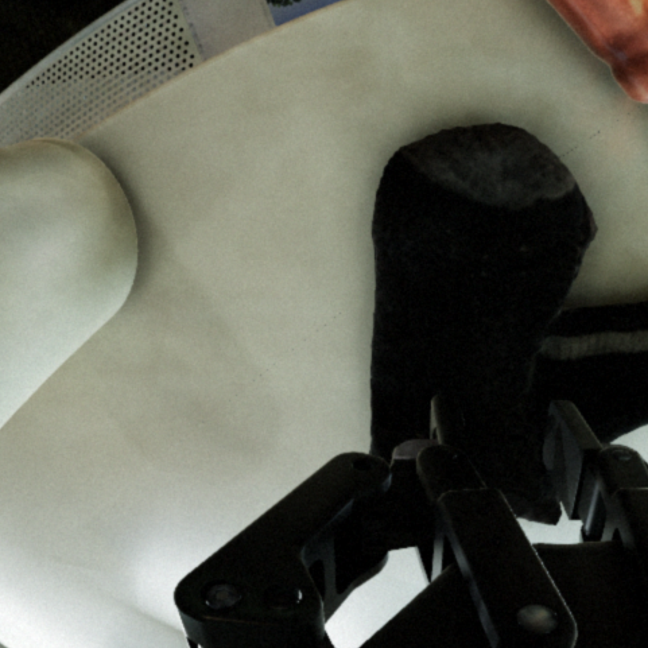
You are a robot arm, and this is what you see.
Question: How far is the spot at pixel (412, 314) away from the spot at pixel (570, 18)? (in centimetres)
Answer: 11.9 cm.

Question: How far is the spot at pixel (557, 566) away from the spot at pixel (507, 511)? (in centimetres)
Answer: 1.4 cm.

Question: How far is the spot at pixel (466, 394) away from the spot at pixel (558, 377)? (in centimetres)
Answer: 3.8 cm.

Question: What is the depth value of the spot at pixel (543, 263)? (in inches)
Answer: 6.6 in.

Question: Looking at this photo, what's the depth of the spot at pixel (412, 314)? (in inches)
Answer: 7.8 in.

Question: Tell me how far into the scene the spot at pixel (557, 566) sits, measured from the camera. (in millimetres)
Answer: 80 mm.

